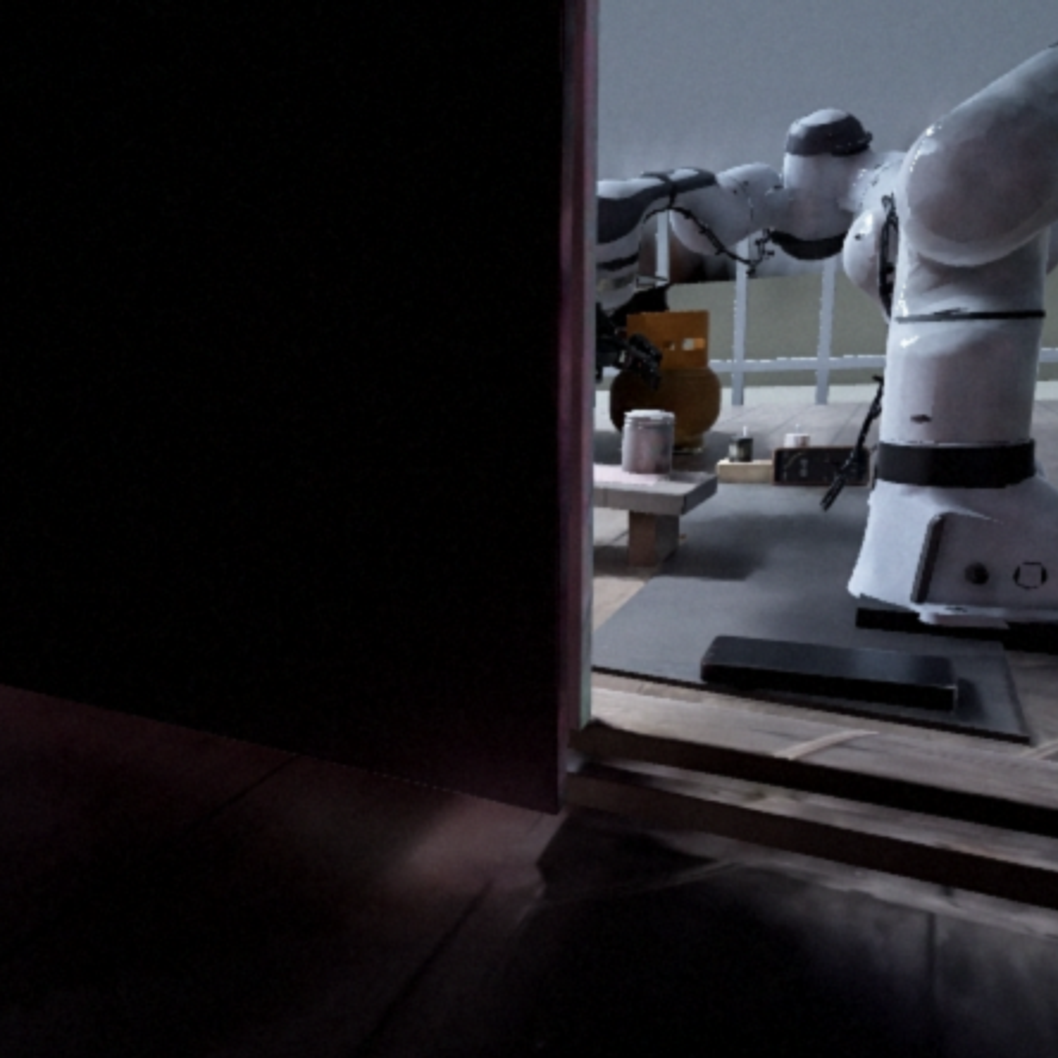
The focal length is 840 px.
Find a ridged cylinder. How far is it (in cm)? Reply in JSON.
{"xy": [651, 451], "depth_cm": 98.2}
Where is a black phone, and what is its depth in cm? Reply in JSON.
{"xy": [727, 654], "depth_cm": 62.1}
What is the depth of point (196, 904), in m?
0.39
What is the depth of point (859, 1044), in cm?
29.5
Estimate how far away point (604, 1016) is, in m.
0.31
